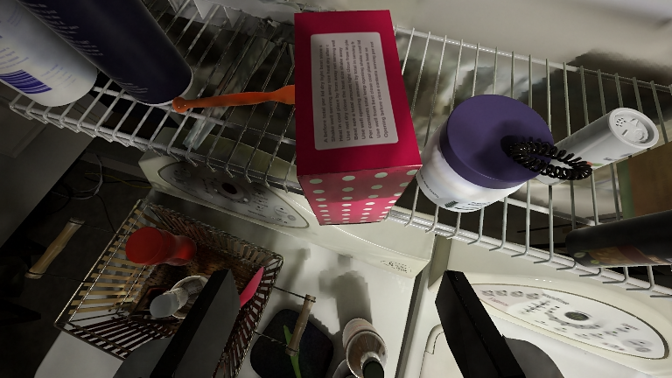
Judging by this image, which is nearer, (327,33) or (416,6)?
(327,33)

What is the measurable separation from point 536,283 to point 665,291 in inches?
6.78

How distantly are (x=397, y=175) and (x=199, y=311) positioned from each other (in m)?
0.11

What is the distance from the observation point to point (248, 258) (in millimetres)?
531

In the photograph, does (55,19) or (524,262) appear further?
(524,262)

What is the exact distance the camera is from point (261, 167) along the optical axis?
0.46m

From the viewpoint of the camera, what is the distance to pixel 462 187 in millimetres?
216

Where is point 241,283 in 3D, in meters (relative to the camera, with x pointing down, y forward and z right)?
(0.207, 0.525, -0.207)

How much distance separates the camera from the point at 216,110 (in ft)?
1.06

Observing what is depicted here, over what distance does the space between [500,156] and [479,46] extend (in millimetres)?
262

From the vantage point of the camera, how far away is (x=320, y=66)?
0.480 feet

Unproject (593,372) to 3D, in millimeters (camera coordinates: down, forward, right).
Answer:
(373, 484, 524)

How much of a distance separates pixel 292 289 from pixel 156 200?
399 mm

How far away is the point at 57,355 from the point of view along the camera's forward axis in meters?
0.47

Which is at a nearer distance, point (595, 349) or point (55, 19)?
point (55, 19)

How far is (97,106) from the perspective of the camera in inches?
55.56

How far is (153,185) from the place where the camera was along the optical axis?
0.57m

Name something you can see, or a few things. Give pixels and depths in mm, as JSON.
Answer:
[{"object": "wire basket", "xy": [292, 351], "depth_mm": 385}, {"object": "red container", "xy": [187, 248], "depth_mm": 511}, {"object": "white jar", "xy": [457, 197], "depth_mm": 232}, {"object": "pink box", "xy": [353, 143], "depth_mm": 127}, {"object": "small black container", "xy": [653, 233], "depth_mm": 185}]
